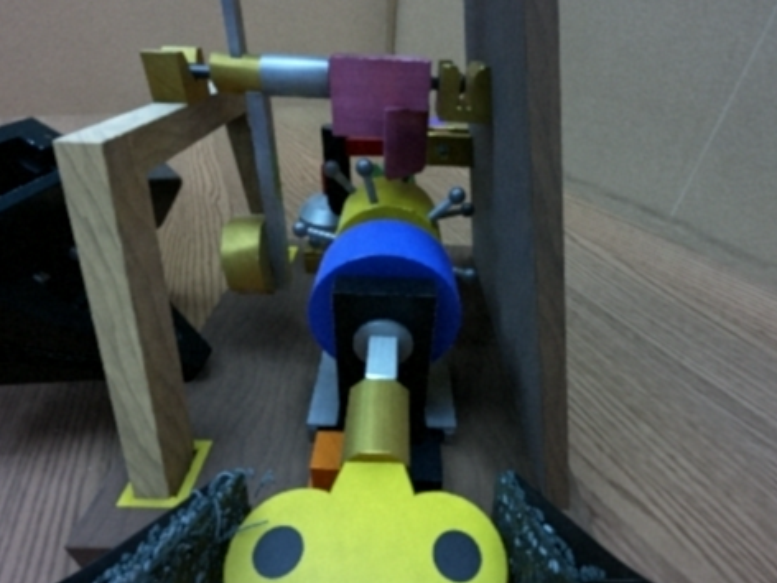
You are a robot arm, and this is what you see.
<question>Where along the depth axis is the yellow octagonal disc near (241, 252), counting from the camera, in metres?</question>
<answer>Approximately 0.17 metres.</answer>
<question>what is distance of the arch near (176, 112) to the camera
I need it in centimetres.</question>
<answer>Approximately 14 centimetres.</answer>
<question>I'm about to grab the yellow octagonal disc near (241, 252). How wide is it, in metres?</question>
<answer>Approximately 0.02 metres.</answer>
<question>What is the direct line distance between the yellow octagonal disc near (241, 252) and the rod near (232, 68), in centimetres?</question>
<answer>Approximately 7 centimetres.</answer>
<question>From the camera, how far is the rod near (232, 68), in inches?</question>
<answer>Approximately 6 inches.</answer>
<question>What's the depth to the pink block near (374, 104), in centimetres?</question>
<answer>Approximately 15 centimetres.</answer>
